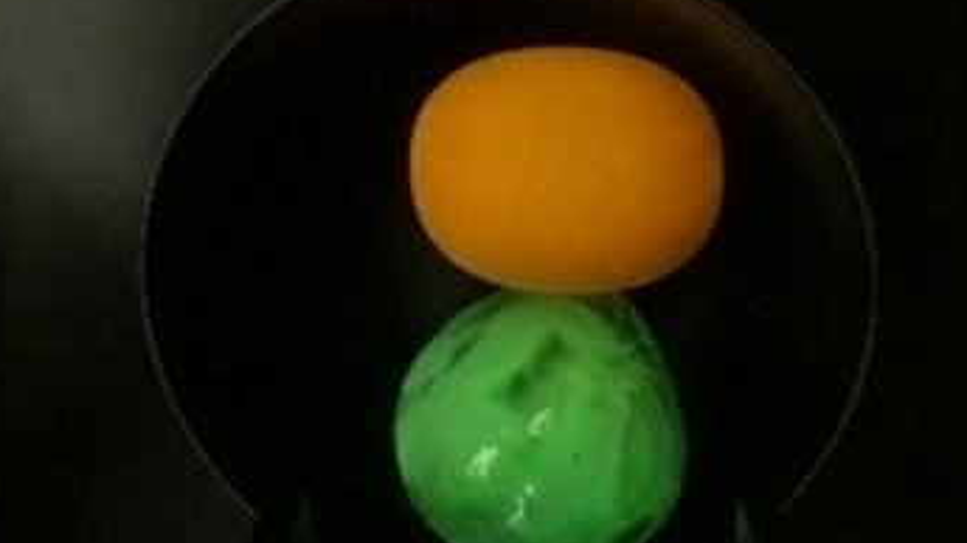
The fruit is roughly 7.0 cm across.
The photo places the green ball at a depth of 16.1 cm.
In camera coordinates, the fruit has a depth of 14.6 cm.
